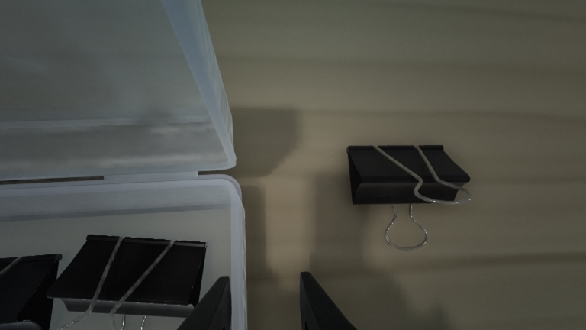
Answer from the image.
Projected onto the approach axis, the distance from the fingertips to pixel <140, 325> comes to 13 mm.
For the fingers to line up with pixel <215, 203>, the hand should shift 23 mm to the left.
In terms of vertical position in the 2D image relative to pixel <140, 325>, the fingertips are further up.
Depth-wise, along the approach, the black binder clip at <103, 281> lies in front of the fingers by 10 mm.
